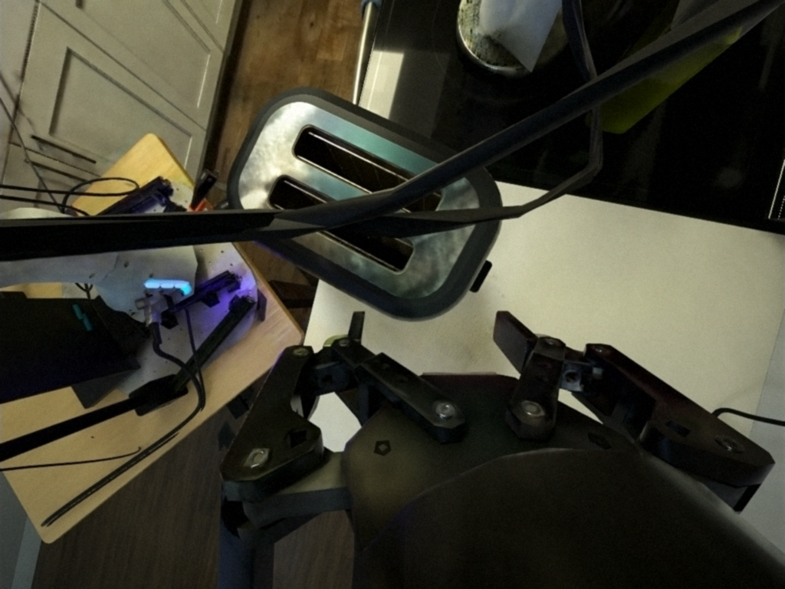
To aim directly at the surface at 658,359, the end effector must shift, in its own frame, down.
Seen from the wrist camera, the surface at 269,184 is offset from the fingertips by 125 millimeters to the left.
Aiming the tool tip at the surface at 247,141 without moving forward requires 146 millimeters to the left and 124 millimeters up.
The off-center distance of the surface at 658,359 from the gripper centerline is 351 millimeters to the right.
